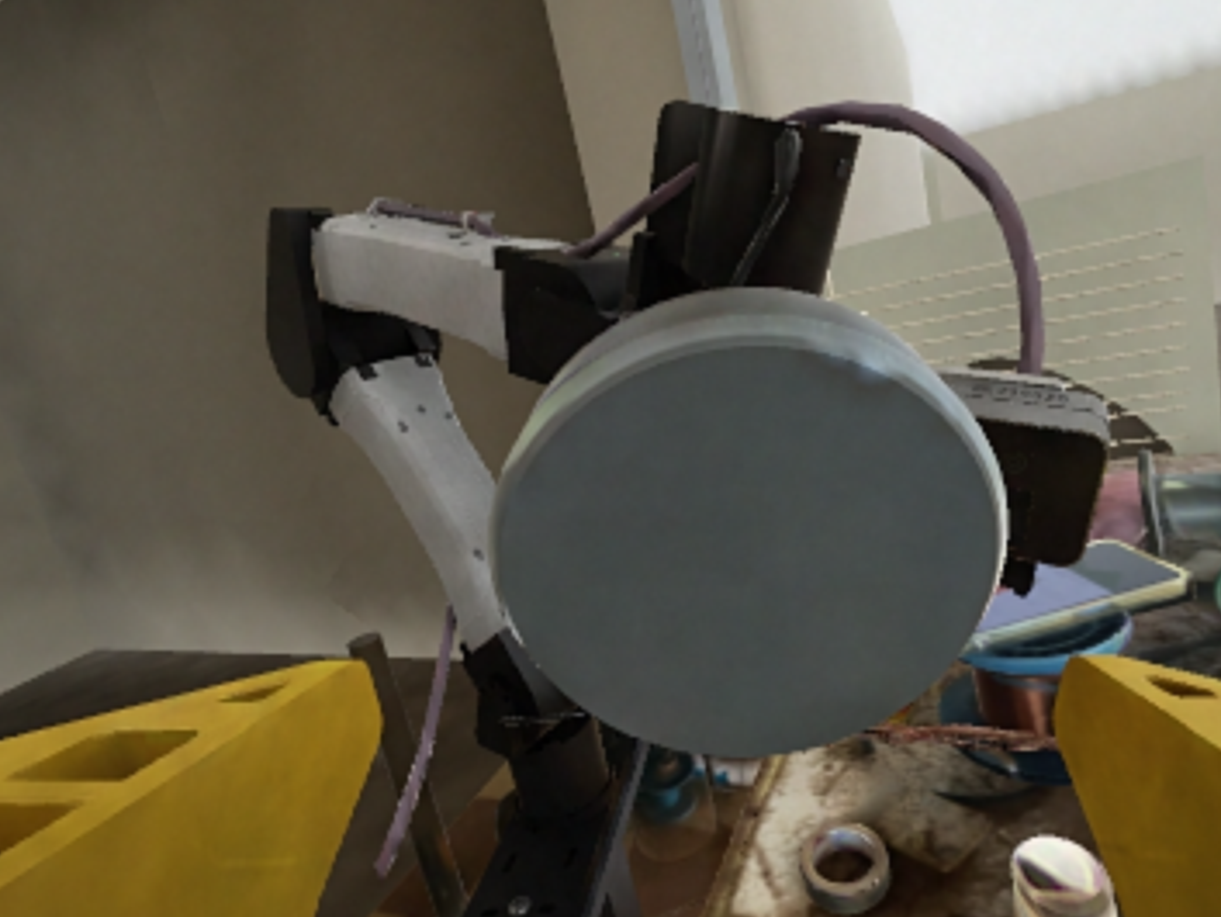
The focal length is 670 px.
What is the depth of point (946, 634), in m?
0.11
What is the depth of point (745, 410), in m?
0.09
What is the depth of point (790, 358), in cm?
8.7
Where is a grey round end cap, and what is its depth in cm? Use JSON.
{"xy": [724, 513], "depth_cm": 9.7}
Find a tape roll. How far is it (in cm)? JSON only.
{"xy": [859, 897], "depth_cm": 35.4}
